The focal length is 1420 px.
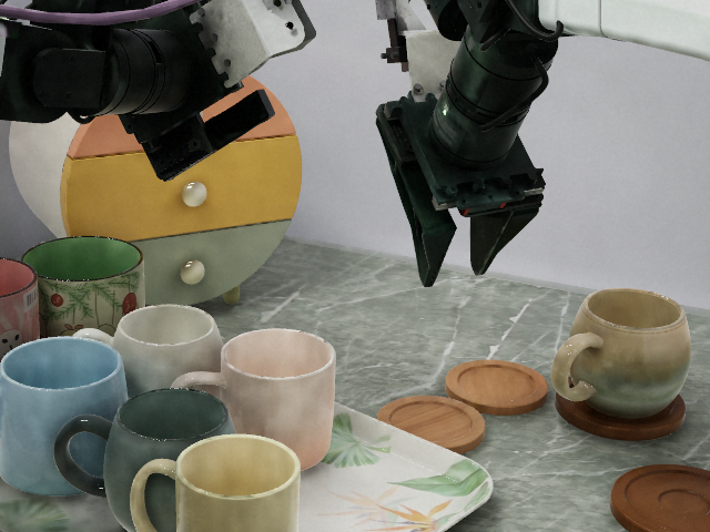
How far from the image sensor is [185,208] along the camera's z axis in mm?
1319

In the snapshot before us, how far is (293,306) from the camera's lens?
140.7 cm

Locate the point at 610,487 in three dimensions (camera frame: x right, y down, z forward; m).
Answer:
(0.200, 0.173, 1.113)

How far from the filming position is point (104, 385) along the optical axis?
3.411 feet

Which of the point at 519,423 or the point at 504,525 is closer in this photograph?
the point at 504,525

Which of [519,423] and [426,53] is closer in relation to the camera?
[426,53]

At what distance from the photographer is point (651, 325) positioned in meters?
1.240

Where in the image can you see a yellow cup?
(206, 489)

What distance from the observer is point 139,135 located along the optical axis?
1.020 meters

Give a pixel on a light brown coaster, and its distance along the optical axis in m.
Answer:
(478, 390), 1.241 m

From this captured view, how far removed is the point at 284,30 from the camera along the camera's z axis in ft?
3.172

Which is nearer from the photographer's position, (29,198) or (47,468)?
(47,468)

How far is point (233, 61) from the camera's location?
98.3 cm

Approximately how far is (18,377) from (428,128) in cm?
38.2

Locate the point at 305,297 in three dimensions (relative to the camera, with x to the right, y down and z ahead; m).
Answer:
(-0.050, 0.032, 1.428)

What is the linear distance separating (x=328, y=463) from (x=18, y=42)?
440mm

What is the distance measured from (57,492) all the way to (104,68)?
0.333 metres

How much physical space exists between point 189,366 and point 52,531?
0.168m

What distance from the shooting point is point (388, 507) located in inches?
41.73

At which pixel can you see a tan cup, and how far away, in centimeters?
(619, 374), 116.0 centimeters
